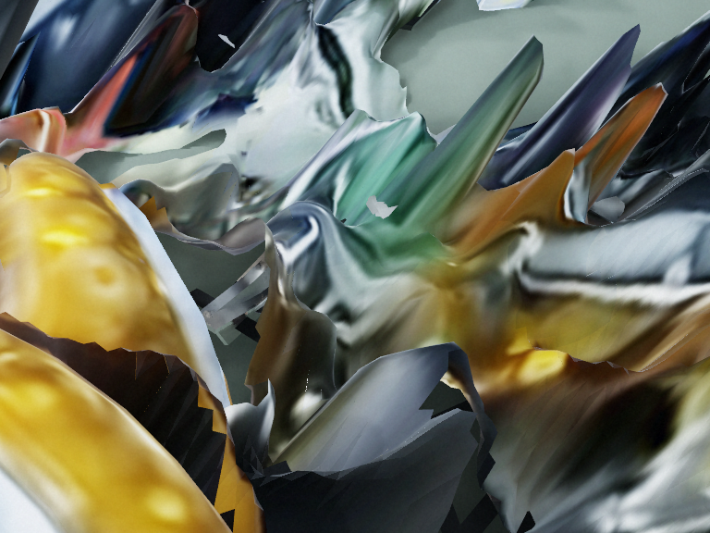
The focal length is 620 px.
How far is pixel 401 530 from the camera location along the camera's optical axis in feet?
0.26

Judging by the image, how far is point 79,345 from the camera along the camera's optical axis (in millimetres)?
83

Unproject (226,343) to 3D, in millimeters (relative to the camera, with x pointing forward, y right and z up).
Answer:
(139, -29, -17)

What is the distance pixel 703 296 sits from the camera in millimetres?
118

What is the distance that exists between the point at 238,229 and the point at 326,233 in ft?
0.08

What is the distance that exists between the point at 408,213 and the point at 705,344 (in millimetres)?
65

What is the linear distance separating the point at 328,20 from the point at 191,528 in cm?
14.6

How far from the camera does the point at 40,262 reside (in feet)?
0.33

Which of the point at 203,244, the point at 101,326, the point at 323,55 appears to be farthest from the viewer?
the point at 323,55

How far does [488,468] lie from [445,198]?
0.189 feet

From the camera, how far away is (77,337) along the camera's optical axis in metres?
0.09

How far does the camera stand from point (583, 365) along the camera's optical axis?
0.11m

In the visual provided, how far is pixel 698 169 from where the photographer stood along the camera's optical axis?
5.03 inches

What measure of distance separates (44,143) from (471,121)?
10.6 centimetres

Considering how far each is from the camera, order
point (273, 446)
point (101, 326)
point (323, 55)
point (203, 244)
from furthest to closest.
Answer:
point (323, 55) > point (203, 244) > point (273, 446) > point (101, 326)

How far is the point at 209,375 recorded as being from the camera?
0.339 feet

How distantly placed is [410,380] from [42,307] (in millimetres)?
59

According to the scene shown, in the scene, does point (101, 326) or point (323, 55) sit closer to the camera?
point (101, 326)

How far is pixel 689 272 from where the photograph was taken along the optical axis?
0.397 ft

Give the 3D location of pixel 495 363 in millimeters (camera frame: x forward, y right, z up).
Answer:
(119, 27, -18)

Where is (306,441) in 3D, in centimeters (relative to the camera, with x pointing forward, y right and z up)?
(11.0, -0.9, -3.1)

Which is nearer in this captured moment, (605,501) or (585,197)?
(605,501)
